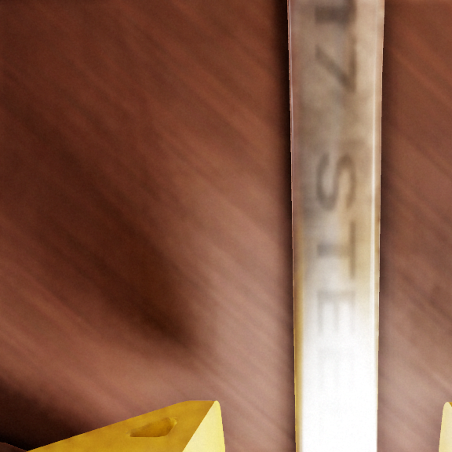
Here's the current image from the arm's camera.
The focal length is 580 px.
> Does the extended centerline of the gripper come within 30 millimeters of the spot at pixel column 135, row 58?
No.
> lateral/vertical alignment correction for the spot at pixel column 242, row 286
Move the gripper 15 millimeters left and 17 millimeters up.
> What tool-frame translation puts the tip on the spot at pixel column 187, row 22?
24 millimeters left, 58 millimeters up and 27 millimeters forward, gripper frame.
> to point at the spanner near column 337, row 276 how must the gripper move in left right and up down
Roughly 1 millimeter right and 22 millimeters up.
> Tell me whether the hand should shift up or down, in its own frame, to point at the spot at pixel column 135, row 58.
In the gripper's frame, pointing straight at the spot at pixel column 135, row 58 requires the gripper to move up.
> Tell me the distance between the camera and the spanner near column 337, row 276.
It's 91 millimeters away.
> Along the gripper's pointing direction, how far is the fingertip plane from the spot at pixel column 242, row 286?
16 millimeters along the approach axis.
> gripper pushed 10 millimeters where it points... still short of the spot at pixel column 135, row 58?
Yes.
